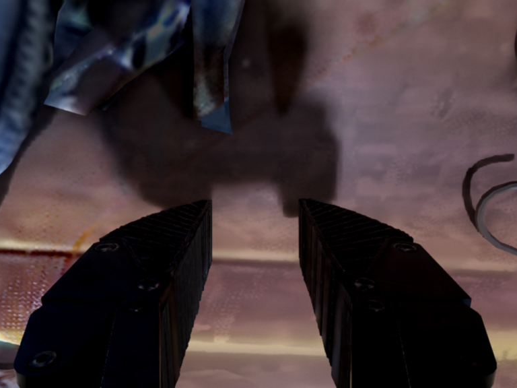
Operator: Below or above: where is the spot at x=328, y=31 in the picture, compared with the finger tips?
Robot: Above
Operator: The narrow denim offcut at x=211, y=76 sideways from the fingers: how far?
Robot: Left 0.7 in
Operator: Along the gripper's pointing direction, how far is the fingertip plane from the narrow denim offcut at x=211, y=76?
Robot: 0.6 in
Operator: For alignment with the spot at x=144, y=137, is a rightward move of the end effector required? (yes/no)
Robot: No
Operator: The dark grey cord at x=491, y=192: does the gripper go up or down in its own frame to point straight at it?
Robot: Up
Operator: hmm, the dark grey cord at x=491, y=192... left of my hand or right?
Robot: Right
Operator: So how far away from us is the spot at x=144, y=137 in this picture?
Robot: 6.2 in
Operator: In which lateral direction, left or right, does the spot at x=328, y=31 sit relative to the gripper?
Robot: Right
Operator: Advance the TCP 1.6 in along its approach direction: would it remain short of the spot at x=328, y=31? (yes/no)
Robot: No
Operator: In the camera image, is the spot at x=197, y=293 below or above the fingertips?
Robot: Below
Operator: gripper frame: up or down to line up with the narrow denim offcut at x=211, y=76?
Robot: Up
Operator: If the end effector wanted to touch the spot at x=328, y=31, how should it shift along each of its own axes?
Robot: Right 1.2 in; up 3.0 in; forward 0.8 in
